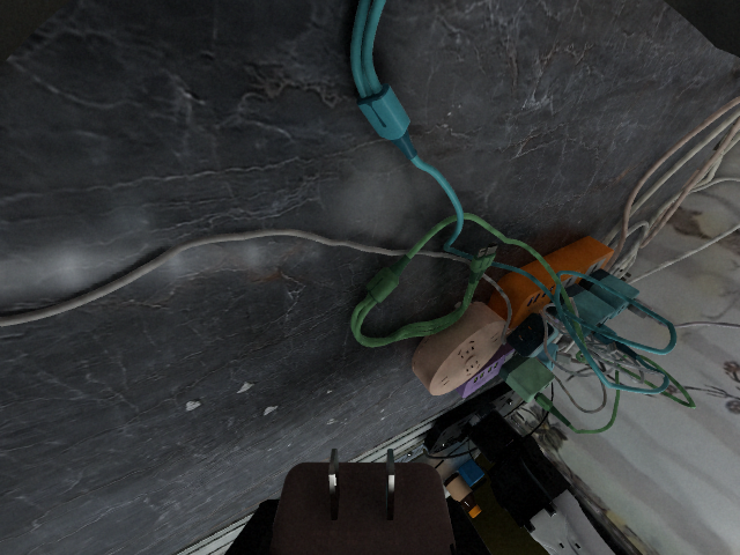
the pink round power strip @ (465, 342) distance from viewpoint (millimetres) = 292
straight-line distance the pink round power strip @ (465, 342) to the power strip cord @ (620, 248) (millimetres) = 266
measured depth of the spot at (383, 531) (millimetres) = 74
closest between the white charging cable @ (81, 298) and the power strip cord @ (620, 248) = white charging cable
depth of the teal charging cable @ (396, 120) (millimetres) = 131
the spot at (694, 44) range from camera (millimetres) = 262
